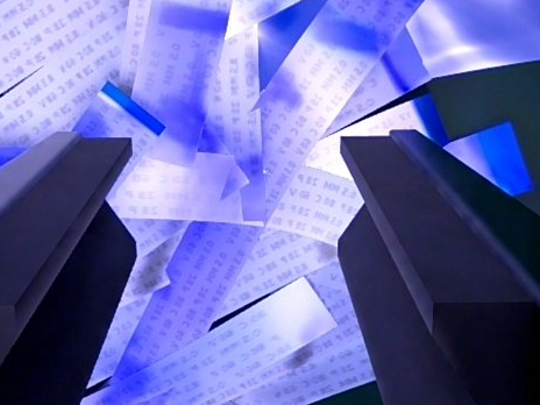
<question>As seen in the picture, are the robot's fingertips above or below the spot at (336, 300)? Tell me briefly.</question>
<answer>In the picture, the robot's fingertips are above the spot at (336, 300).</answer>
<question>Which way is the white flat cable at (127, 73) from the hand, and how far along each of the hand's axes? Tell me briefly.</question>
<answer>Shift 0.026 m to the left, 0.011 m up and 0.066 m forward.</answer>
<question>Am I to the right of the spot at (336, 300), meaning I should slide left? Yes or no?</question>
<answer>No.</answer>
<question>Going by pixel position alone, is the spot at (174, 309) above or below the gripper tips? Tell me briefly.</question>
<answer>The spot at (174, 309) appears below the gripper tips in the camera image.</answer>
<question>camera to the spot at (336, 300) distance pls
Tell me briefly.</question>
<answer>The depth is 0.199 m.</answer>
